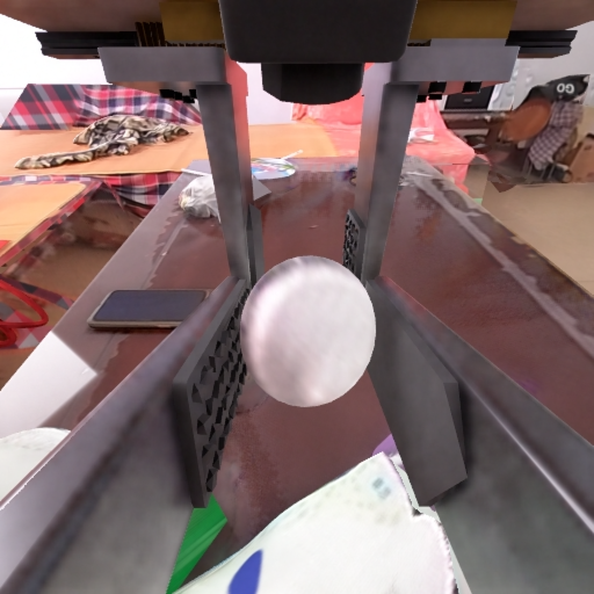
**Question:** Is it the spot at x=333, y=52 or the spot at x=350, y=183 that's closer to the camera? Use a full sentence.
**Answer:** Of the spot at x=333, y=52 and the spot at x=350, y=183, nearest the camera position is the spot at x=333, y=52.

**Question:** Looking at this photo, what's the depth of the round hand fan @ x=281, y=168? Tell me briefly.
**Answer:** The round hand fan @ x=281, y=168 sits 886 mm from the camera.

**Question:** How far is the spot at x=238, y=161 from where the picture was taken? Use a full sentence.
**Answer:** In camera coordinates, the spot at x=238, y=161 has a depth of 80 mm.

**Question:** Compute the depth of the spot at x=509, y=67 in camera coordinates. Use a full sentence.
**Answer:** From the lens, the spot at x=509, y=67 is about 64 mm away.

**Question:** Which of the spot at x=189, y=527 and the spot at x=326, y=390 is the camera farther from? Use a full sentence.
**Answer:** Of the spot at x=189, y=527 and the spot at x=326, y=390, the more remote from the camera is the spot at x=189, y=527.

